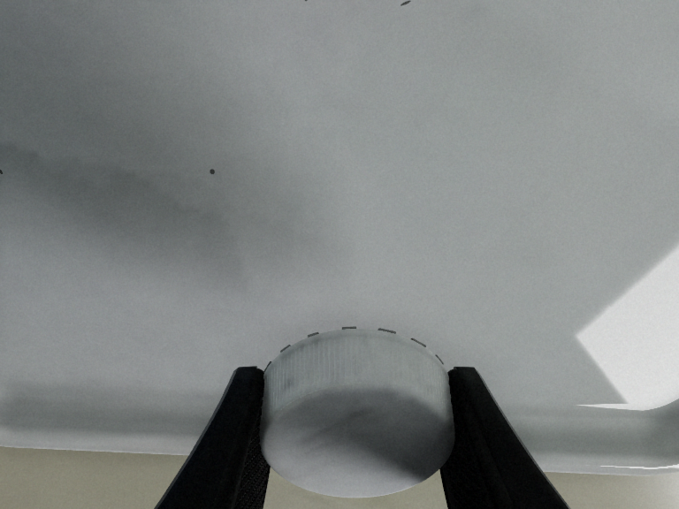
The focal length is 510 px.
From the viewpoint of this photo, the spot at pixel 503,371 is 6.0 inches away.
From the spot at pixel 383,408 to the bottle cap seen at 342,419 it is 0.3 inches.
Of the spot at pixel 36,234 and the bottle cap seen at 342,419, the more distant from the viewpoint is the spot at pixel 36,234.
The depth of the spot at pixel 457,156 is 4.8 inches.
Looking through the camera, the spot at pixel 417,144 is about 4.7 inches away.
